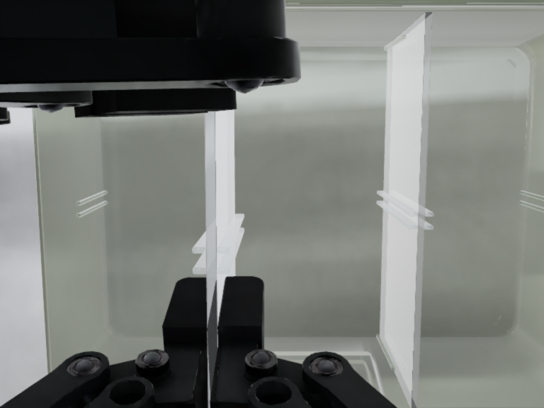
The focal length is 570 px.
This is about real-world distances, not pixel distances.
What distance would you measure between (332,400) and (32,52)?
0.067 meters

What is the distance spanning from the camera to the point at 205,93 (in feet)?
0.244

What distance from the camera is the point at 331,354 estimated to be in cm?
9.1

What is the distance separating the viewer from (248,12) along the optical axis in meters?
0.034

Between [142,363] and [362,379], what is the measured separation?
3.4 centimetres

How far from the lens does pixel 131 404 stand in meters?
0.080

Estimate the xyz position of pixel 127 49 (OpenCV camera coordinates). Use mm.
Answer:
(-8, -9, 32)

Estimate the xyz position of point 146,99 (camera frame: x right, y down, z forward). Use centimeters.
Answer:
(-1.5, -1.3, 7.0)

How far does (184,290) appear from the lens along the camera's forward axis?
0.110 m

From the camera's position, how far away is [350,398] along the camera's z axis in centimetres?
8.2

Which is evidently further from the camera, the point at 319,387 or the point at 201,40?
the point at 319,387

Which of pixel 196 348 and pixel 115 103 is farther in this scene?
pixel 196 348

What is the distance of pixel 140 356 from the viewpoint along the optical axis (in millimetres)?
91

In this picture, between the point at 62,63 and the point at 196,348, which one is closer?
the point at 62,63

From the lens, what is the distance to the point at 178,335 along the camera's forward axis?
0.099 m

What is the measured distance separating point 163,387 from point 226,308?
0.020 metres

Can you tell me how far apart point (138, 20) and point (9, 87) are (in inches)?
1.53
